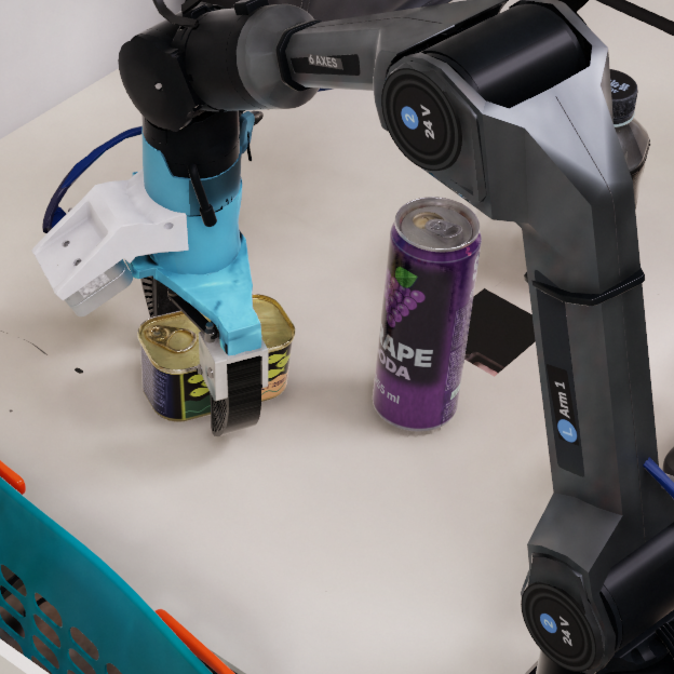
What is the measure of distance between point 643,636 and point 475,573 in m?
0.185

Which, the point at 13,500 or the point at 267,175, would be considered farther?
the point at 267,175

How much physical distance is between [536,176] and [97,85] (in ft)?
2.402

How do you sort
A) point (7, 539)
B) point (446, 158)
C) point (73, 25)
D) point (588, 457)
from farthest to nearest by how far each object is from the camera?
1. point (73, 25)
2. point (7, 539)
3. point (588, 457)
4. point (446, 158)

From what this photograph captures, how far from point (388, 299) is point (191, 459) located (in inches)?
6.44

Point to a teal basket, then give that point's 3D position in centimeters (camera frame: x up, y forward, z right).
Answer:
(107, 602), at (-14.9, 119.6, -12.9)

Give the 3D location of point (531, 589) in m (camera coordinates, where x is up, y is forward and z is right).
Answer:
(-0.132, 1.115, 0.102)

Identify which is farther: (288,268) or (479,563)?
(288,268)

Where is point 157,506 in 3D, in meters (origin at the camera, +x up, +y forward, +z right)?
(-0.106, 1.328, -0.112)

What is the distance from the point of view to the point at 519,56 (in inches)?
39.97

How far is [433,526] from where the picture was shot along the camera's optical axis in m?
1.330

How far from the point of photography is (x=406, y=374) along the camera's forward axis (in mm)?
1357

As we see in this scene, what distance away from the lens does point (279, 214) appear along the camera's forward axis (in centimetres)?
156.1

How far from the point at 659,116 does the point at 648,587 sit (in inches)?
26.21

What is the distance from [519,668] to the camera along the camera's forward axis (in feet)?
4.091

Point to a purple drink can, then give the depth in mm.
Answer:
(429, 348), 1340 mm

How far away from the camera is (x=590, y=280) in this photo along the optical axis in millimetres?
1023

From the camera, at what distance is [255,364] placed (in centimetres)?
129.0

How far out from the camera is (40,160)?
1.592 meters
